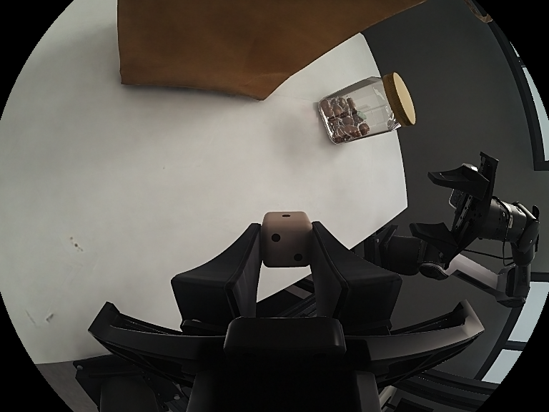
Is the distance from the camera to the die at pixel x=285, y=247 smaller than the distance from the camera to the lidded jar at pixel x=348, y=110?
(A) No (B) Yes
(B)
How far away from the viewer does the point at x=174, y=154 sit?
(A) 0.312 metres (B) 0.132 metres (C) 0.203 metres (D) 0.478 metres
(C)
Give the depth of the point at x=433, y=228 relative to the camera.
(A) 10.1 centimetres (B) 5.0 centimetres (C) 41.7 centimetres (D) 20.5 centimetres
(D)
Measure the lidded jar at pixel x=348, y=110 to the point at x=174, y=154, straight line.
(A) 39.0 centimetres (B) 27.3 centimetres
(B)
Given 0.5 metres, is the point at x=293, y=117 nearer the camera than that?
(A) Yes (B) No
(A)
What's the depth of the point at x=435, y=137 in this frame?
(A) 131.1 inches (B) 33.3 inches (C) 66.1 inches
(B)
